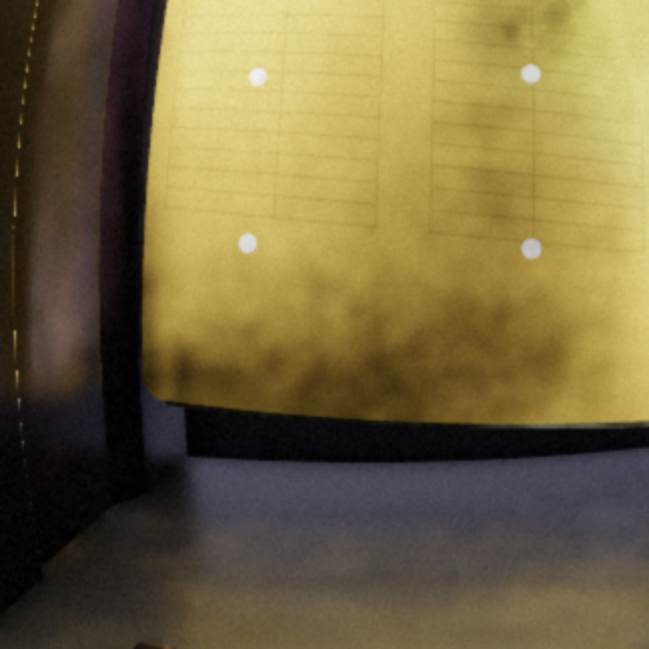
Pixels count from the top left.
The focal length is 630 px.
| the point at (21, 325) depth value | 21.9 cm |
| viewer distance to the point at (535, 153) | 24.5 cm |
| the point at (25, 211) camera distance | 21.8 cm |
